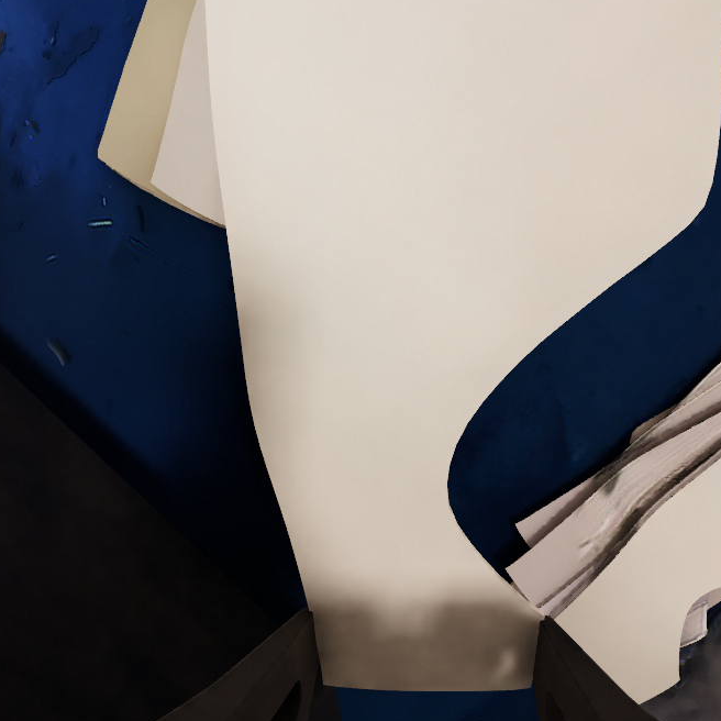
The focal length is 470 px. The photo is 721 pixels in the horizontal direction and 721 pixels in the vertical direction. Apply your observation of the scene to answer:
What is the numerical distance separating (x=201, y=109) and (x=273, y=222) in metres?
0.212

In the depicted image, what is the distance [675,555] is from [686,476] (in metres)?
0.031

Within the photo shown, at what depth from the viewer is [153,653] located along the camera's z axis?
0.171m

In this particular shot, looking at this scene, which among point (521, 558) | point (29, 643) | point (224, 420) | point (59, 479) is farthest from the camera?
point (224, 420)

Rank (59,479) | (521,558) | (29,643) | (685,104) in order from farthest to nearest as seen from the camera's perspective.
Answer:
(59,479) → (521,558) → (29,643) → (685,104)

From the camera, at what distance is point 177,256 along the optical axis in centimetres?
28.0

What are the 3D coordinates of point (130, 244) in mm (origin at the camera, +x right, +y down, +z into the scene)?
(-121, -58, 294)

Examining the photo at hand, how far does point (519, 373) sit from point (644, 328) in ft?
0.174

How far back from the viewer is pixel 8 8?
32.4cm

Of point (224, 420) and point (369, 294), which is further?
point (224, 420)

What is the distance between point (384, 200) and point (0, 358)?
355 millimetres

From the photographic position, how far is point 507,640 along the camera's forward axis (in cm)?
9.1

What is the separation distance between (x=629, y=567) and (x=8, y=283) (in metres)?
0.384

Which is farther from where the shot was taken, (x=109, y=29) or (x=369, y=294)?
(x=109, y=29)

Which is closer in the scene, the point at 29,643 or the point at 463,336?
the point at 463,336

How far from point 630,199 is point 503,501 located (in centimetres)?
16.4

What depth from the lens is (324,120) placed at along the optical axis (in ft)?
0.248

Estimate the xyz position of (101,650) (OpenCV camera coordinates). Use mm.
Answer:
(-88, 102, 165)

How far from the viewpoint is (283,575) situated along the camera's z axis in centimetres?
25.7

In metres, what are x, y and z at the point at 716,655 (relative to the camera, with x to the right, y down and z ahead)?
(0.147, 0.122, 0.157)

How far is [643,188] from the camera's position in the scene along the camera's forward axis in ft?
0.224

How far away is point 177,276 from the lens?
11.05 inches

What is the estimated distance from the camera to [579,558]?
0.176 meters
